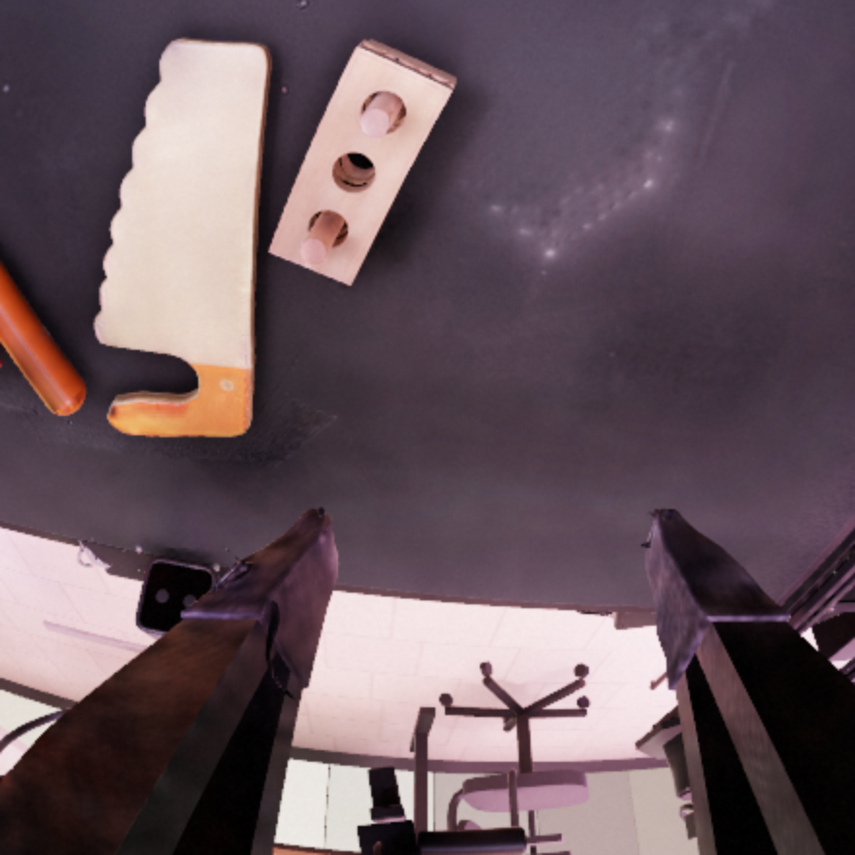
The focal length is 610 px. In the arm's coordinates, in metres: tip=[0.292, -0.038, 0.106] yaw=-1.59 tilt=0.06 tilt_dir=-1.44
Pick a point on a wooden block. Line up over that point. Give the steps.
Wooden block: at (403, 78)
Spot straight below the gripper: (480, 208)
Error right in the picture ≈ -0.020 m
Error up in the picture ≈ 0.051 m
Picture right, in the arm's axes = (cos(yaw), sin(yaw)) = (cos(-1.59), sin(-1.59)) = (-0.019, -1.000)
Picture up, in the arm's axes = (-sin(yaw), cos(yaw)) = (1.000, -0.019)
Move = error right × picture right + error up × picture up = -0.020 × (-0.019, -1.000) + 0.051 × (1.000, -0.019) = (0.051, 0.019) m
Target = tip + move = (0.292, -0.038) + (0.051, 0.019) = (0.343, -0.019) m
Length of the move = √(0.051² + 0.019²) = 0.054 m
Lined up before the move (within 0.02 m)? 0.054 ≥ 0.02, so no
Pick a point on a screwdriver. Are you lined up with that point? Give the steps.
Screwdriver: at (59, 372)
Spot straight below the gripper: (480, 208)
Error right in the picture ≈ -0.183 m
Error up in the picture ≈ -0.047 m
Picture right, in the arm's axes = (cos(yaw), sin(yaw)) = (cos(-1.59), sin(-1.59)) = (-0.019, -1.000)
Picture up, in the arm's axes = (-sin(yaw), cos(yaw)) = (1.000, -0.019)
Move = error right × picture right + error up × picture up = -0.183 × (-0.019, -1.000) + (-0.047) × (1.000, -0.019) = (-0.044, 0.184) m
Target = tip + move = (0.292, -0.038) + (-0.044, 0.184) = (0.248, 0.146) m
Length of the move = √((-0.044)² + 0.184²) = 0.189 m
Lined up (within 0.02 m)? 0.189 ≥ 0.02, so no
